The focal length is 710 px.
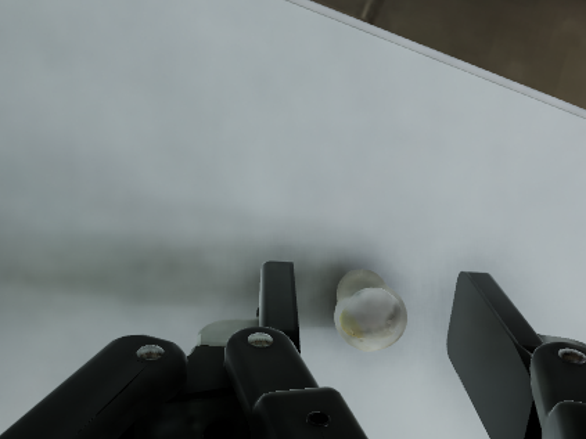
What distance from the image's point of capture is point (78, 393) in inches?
3.93

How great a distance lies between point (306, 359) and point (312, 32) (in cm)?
8.1

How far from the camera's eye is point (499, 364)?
0.137m

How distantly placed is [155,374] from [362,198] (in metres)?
0.081

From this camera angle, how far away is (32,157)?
0.540 feet

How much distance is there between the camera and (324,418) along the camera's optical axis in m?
0.091

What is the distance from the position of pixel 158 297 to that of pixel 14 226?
39mm

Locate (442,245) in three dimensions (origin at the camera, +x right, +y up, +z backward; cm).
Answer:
(3.7, -0.7, -17.7)

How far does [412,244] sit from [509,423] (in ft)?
0.185

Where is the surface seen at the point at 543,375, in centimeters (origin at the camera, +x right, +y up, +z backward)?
(4.1, -2.5, -11.7)

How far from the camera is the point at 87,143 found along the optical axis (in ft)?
0.540

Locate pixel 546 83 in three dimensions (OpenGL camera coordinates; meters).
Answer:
(0.317, 0.169, -0.928)

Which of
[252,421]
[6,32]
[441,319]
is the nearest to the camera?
[252,421]

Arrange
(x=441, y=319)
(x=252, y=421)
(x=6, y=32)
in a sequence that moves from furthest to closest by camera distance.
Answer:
1. (x=441, y=319)
2. (x=6, y=32)
3. (x=252, y=421)

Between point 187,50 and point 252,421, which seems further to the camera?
point 187,50

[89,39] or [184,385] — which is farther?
[89,39]

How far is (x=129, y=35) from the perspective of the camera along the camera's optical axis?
159 millimetres

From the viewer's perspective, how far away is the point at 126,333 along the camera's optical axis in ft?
0.584

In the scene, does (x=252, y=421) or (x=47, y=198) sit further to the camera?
(x=47, y=198)

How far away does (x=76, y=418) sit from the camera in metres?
0.094

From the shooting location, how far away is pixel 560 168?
0.174 metres

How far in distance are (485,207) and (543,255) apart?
0.020m

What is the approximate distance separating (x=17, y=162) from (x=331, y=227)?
0.252ft
